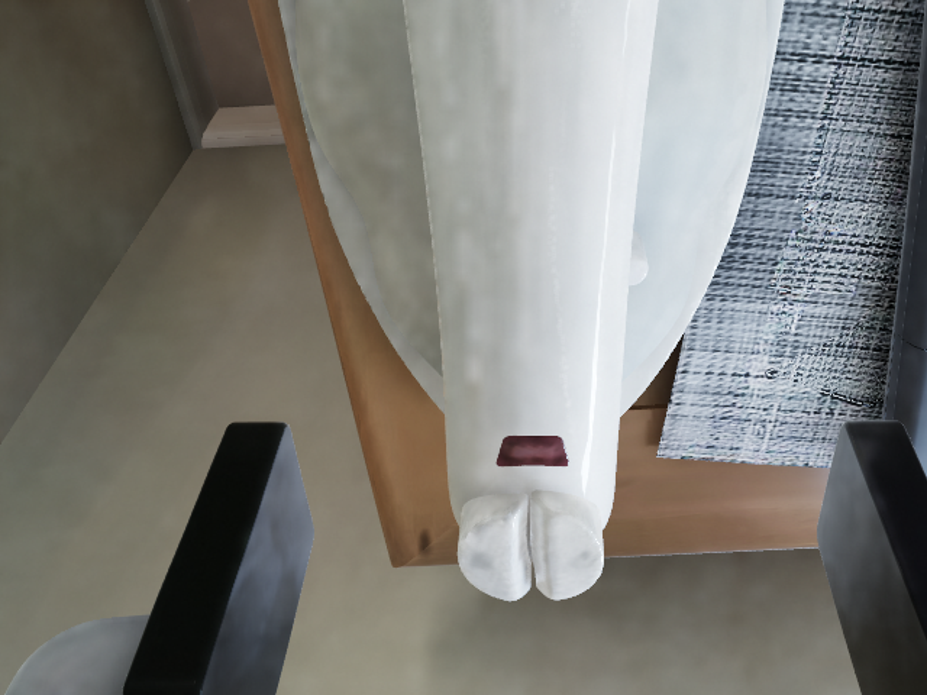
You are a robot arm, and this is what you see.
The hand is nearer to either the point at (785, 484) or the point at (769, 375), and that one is the point at (769, 375).
